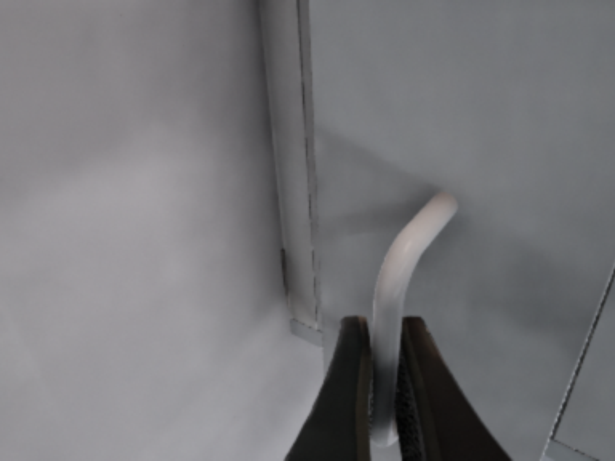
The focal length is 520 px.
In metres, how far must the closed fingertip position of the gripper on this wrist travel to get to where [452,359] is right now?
0.026

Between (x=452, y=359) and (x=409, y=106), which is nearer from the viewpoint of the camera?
(x=409, y=106)

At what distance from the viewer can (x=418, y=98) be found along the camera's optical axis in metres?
0.109

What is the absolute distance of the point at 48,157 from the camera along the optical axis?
18.5 cm

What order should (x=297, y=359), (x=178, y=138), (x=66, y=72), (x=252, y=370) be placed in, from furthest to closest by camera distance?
(x=297, y=359), (x=252, y=370), (x=178, y=138), (x=66, y=72)

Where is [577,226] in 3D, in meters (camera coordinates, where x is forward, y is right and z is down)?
(0.102, 0.055, -0.001)

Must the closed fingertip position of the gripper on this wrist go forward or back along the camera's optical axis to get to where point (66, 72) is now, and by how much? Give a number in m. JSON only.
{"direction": "forward", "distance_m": 0.049}

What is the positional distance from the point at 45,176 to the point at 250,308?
156 millimetres

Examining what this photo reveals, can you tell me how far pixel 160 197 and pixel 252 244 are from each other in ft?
0.252

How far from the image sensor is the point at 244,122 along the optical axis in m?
0.261

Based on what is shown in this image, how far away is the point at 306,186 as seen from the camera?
0.284m

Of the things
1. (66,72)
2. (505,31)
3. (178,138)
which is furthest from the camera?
(178,138)

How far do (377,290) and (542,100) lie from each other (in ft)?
0.159

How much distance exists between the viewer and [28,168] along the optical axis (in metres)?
0.180

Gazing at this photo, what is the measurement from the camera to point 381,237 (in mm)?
136

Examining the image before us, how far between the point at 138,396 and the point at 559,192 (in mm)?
224

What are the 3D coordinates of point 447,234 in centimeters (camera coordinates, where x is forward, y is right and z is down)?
(12.3, 3.4, 0.1)

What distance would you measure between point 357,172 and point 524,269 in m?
0.046

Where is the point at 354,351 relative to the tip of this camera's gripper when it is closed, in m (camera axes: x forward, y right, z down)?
(-0.017, -0.008, -0.002)

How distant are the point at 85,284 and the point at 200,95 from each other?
0.093 metres

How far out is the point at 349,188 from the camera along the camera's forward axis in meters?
0.133

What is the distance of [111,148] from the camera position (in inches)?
8.02

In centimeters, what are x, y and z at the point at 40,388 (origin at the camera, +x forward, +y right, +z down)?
(21.1, -10.4, 6.2)

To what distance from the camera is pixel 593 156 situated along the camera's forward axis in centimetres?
9.4

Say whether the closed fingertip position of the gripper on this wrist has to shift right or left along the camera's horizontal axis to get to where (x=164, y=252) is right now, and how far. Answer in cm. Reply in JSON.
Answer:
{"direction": "left", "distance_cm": 8.4}

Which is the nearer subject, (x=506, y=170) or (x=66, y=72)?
(x=506, y=170)

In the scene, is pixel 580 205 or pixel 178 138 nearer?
pixel 580 205
